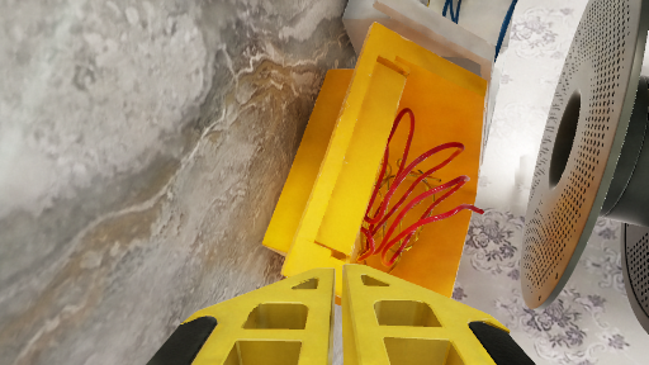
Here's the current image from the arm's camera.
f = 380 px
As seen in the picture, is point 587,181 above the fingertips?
Yes.
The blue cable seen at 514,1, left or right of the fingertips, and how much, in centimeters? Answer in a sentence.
For the fingers to line up with the blue cable seen at 514,1, the hand should shift 9.5 cm to the right.
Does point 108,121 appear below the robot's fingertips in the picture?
No.
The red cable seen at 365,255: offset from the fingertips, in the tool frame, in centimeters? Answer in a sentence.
You'd move 1.7 cm to the right, 7.2 cm down and 9.4 cm forward.
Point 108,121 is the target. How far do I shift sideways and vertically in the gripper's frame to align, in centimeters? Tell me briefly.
You'd move 6.0 cm to the left and 3.5 cm up.
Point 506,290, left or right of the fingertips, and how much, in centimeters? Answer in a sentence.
For the fingers to line up with point 506,290, the hand should shift 16.2 cm to the right.
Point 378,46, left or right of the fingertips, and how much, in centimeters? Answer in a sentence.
For the fingers to line up with point 378,46, the hand should shift 1.7 cm to the right.
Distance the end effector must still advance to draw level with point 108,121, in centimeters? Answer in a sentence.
Projected onto the approach axis, the distance from the fingertips to point 108,121 comes to 2.1 cm.
